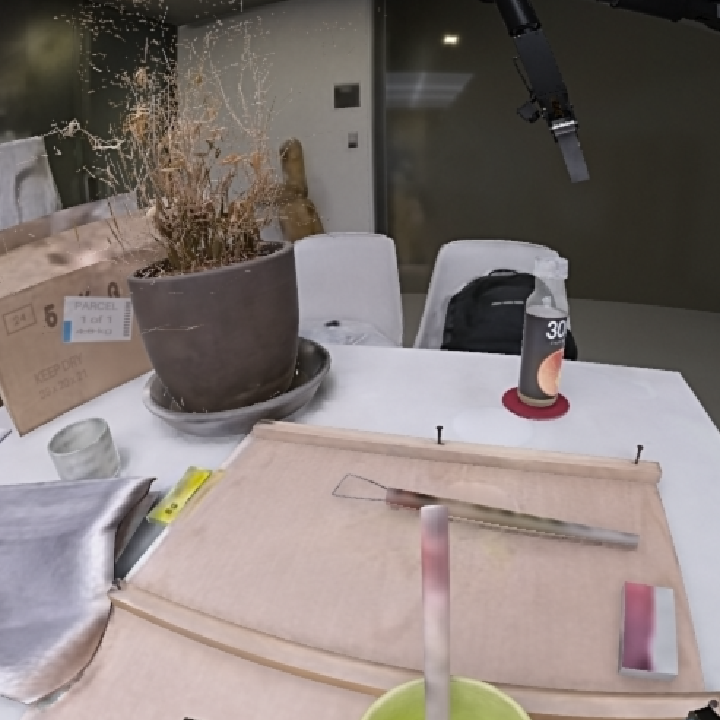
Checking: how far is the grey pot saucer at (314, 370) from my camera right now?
around 0.657 meters
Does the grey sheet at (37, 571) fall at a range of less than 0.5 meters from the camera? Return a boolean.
true
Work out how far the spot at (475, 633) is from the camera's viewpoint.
around 0.274 meters
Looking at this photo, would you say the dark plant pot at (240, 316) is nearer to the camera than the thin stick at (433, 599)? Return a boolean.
false
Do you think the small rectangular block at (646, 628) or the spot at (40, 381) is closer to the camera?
the small rectangular block at (646, 628)
